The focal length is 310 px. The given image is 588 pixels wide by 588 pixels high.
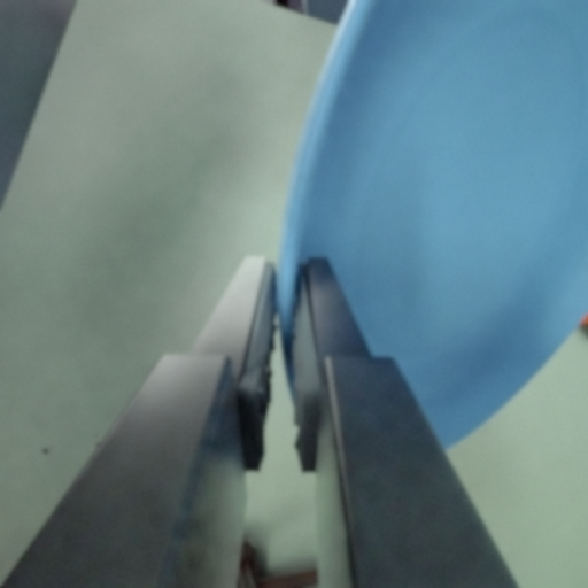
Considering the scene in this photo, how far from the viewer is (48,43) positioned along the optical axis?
1.249 meters

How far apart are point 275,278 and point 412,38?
0.201 ft

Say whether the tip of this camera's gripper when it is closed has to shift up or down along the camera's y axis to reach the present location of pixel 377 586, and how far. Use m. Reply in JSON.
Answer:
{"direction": "down", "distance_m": 0.015}

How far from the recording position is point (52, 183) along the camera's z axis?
29.9cm

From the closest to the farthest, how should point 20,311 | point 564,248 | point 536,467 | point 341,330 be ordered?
point 341,330
point 564,248
point 20,311
point 536,467

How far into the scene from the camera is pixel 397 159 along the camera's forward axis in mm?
82

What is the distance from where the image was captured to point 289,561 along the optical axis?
247mm

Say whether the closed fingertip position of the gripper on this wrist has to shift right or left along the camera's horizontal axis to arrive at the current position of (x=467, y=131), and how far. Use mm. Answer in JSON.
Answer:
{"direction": "right", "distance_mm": 53}

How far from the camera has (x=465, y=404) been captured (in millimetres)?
152

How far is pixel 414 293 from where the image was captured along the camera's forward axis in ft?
0.371

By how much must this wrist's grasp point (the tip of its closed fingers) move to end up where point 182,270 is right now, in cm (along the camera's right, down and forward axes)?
(-11.0, -2.3, 23.4)

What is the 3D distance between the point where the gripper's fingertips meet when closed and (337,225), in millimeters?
23

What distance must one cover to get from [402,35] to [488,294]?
0.391 ft

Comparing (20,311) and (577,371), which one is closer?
(20,311)

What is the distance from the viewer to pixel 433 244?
106mm

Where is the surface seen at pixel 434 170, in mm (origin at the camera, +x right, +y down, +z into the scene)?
(42, -37, 91)

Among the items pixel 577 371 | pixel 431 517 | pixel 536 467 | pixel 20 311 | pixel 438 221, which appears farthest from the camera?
pixel 577 371

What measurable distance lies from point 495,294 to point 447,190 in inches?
3.09

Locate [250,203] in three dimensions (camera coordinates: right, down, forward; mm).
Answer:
(-50, -104, 355)

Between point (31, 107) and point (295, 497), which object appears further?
point (31, 107)

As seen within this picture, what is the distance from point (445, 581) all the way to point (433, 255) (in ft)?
0.349

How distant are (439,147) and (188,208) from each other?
29.3 cm

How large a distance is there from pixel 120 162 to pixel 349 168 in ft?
1.115

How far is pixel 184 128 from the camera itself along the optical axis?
0.366 m

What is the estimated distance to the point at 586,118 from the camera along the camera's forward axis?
0.397 ft

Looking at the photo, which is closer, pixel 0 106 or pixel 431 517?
pixel 431 517

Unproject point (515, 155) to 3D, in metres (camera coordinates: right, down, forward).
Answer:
(0.078, -0.049, 0.108)
